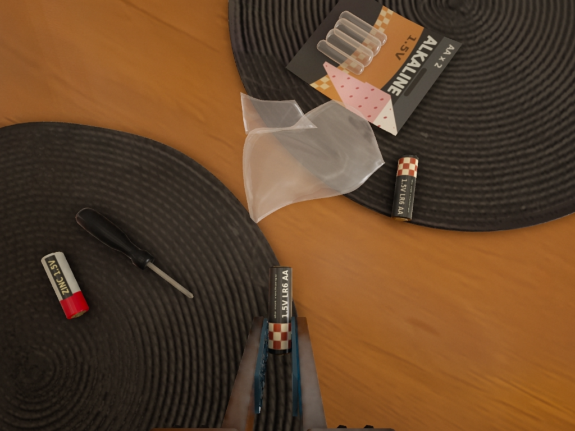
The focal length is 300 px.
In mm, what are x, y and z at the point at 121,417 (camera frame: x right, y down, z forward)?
(-119, 144, 214)

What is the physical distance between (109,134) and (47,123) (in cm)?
5.5

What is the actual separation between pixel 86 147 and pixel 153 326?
0.509 feet

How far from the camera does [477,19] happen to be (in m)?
0.256

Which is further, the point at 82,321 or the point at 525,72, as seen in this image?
the point at 525,72

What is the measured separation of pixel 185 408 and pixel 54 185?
0.201m

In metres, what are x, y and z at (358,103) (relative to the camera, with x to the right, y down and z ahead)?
(0.058, -0.091, 0.244)

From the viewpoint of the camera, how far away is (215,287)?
227 millimetres

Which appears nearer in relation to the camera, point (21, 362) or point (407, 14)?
point (21, 362)

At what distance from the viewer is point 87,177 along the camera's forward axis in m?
0.243

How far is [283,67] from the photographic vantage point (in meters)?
0.254

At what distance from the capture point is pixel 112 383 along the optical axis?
0.218 meters

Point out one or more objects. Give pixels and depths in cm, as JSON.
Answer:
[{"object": "battery blister pack", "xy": [378, 59], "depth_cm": 25.1}, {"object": "clear plastic bag", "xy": [324, 135], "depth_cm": 23.3}, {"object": "black handled screwdriver", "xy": [108, 237], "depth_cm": 22.0}]

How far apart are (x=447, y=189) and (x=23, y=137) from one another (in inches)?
13.67

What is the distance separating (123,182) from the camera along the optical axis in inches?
9.52

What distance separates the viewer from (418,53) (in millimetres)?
248

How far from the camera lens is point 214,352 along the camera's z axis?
0.219 metres

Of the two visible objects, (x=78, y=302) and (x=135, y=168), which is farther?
(x=135, y=168)
